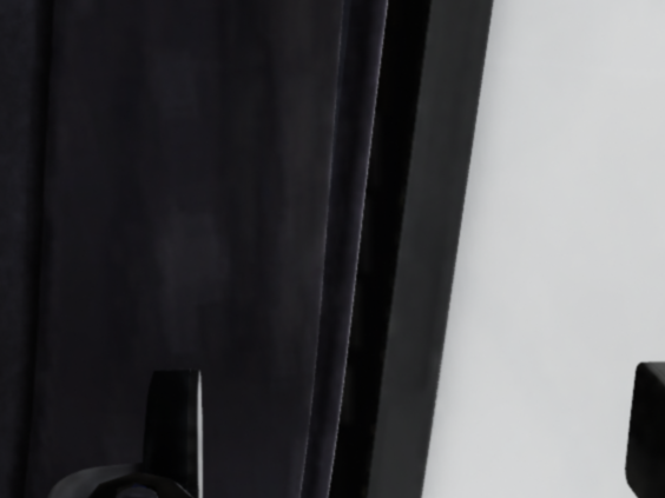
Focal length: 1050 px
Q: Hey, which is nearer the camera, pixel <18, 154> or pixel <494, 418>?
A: pixel <18, 154>
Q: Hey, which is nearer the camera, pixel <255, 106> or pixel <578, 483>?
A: pixel <255, 106>
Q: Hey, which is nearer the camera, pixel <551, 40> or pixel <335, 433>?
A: pixel <335, 433>
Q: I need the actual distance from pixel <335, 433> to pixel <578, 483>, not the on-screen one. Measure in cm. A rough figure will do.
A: 12
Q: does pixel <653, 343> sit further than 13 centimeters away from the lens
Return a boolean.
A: True
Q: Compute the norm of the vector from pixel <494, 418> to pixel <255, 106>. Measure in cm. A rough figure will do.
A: 15
